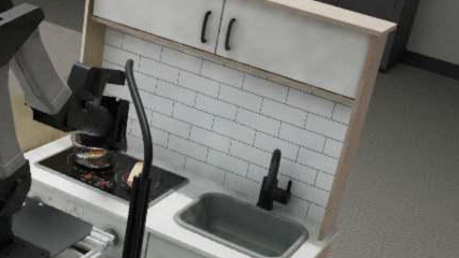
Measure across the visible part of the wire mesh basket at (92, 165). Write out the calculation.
Physical size ≈ 9.4 cm
Edges: (72, 144), (111, 165)
Apparent size = √((111 - 72)² + (165 - 144)²) = 44 px
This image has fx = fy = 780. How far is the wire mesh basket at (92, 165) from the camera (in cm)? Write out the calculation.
Distance = focal length × physical size / apparent size = 780 × 9.4 / 44 = 166.6 cm
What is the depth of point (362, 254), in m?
2.965
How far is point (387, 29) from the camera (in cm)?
136.7
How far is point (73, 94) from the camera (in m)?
1.314
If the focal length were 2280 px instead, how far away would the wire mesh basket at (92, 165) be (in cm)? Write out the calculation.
Distance = focal length × physical size / apparent size = 2280 × 9.4 / 44 = 487.1 cm
